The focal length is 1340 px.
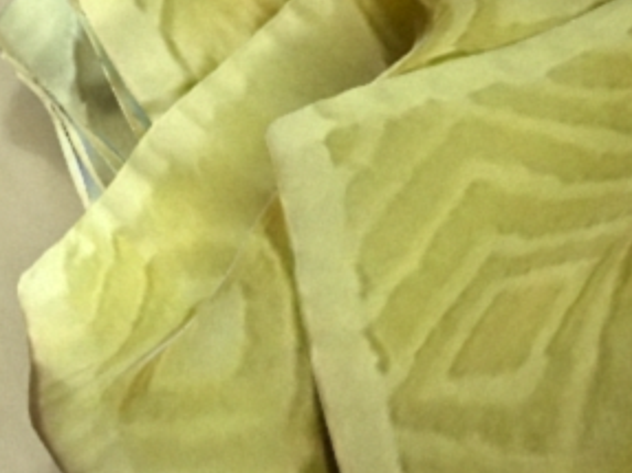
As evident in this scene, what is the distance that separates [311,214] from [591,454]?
68mm

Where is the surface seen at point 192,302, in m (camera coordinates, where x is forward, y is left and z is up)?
(0.251, 0.023, -0.012)

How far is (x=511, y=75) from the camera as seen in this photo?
0.225 meters

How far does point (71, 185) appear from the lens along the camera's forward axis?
309 millimetres

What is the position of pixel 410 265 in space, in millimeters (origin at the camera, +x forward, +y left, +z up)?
(213, -15, -4)

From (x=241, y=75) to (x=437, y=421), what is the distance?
3.37 inches

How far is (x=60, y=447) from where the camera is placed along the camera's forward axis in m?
0.228

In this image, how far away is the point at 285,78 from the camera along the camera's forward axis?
24.7 centimetres

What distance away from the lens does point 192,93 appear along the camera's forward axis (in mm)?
248

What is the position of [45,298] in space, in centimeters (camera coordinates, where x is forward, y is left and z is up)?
(26.2, 5.3, -1.2)

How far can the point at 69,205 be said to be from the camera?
307 millimetres

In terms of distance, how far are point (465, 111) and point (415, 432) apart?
5.8 centimetres

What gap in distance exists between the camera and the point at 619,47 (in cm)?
22.2

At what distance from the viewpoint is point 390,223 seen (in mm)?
217

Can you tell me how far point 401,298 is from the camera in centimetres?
21.0
